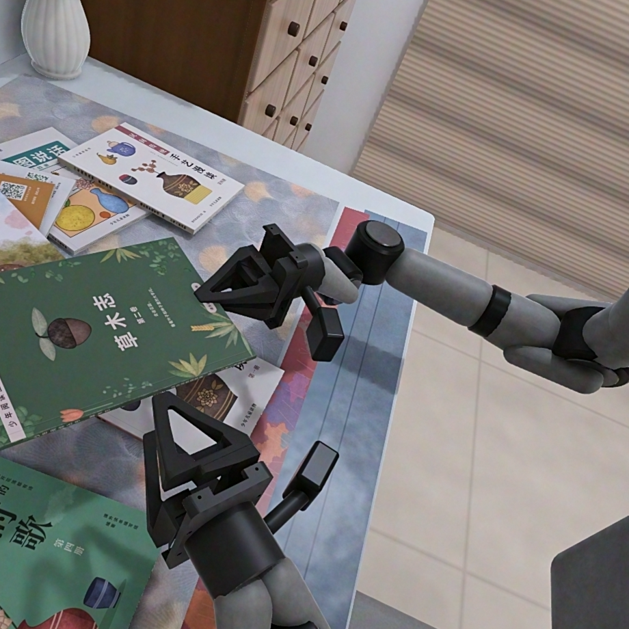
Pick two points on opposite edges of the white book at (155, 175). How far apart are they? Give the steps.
True size ~ 23.3 cm
Endpoints: (89, 140), (220, 210)
Size in the image = sqrt((220 - 89)**2 + (210 - 140)**2) = 149 px
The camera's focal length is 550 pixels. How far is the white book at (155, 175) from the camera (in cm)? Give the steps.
Distance from the camera = focal length * true size / size in the image = 550 * 23.3 / 149 = 86.0 cm
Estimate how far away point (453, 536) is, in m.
1.462
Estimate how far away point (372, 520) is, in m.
1.423
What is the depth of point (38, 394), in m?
0.423
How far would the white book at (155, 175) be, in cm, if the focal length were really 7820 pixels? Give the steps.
Distance from the camera = focal length * true size / size in the image = 7820 * 23.3 / 149 = 1222.9 cm
